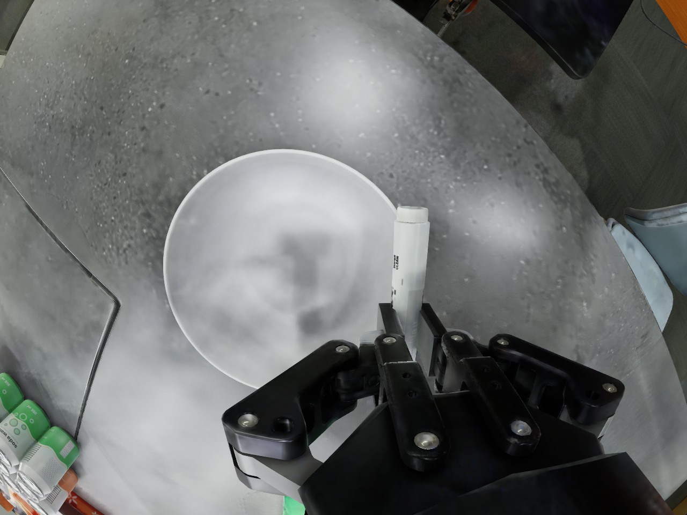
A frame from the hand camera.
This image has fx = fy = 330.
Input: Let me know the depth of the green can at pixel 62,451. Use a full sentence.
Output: The distance between the lens and the green can at pixel 62,451 is 31.9 centimetres.
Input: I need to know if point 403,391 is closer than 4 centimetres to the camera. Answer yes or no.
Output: no
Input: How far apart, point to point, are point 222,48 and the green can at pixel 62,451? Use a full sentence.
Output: The actual distance between point 222,48 and the green can at pixel 62,451 is close to 59.1 centimetres.
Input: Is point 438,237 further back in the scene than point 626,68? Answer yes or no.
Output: no
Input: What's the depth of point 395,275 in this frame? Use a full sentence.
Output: The z-distance from the camera to point 395,275 is 15.3 centimetres.
